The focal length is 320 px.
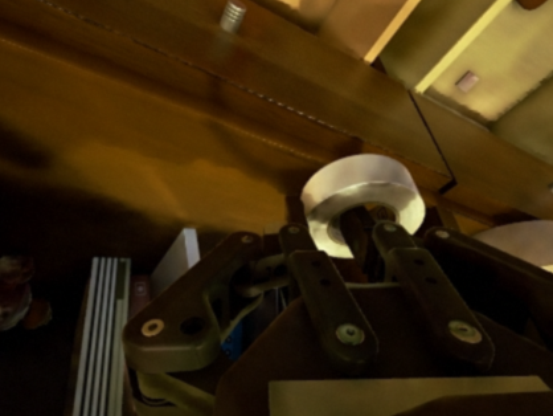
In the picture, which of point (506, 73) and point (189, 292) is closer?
point (189, 292)

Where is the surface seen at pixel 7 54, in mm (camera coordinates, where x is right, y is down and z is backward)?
(-115, -65, -132)

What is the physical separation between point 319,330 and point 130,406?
245 mm

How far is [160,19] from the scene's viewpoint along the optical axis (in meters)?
0.16

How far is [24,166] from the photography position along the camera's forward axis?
0.603ft

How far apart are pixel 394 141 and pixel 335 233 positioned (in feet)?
0.29

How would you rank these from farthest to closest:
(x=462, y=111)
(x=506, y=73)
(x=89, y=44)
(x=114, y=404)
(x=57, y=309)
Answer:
(x=462, y=111), (x=506, y=73), (x=57, y=309), (x=114, y=404), (x=89, y=44)

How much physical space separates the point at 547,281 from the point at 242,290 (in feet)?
0.31

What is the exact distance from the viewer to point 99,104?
15.2 centimetres

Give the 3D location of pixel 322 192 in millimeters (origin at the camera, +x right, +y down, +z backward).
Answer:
(21, -7, -146)

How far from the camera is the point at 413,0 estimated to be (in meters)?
0.28

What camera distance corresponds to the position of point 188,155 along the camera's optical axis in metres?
0.18

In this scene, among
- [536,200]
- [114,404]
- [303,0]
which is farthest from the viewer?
[303,0]

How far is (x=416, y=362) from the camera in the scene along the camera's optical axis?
0.240 feet

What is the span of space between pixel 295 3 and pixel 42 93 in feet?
1.26

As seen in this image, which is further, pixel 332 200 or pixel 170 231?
pixel 170 231

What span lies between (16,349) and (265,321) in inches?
10.88

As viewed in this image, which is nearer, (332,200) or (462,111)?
(332,200)

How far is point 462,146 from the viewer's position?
10.86 inches

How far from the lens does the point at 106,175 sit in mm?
192

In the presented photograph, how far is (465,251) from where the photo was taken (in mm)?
113

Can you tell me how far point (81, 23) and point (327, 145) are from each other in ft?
0.46

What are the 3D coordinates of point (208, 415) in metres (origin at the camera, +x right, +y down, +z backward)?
(-0.016, 0.047, -0.076)
